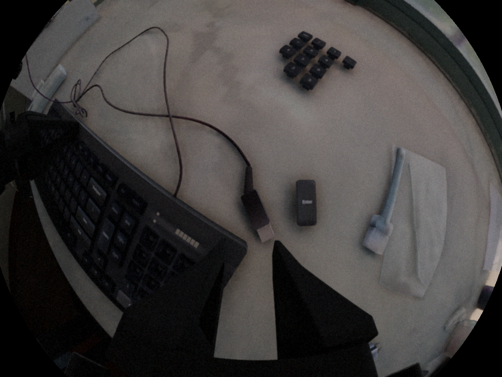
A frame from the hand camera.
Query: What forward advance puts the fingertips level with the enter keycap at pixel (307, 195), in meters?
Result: About 0.042 m
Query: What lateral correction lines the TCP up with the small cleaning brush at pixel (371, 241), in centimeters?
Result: Right: 11.1 cm
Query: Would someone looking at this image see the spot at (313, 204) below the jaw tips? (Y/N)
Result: N
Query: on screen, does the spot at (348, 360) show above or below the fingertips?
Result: Below
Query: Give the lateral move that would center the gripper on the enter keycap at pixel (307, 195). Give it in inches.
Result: Right: 1.8 in
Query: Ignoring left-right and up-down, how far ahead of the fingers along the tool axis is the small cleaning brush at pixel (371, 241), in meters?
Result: About 0.021 m
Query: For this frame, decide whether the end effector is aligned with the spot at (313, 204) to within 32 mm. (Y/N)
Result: N
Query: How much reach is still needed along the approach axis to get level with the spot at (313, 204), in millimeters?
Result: About 38 mm
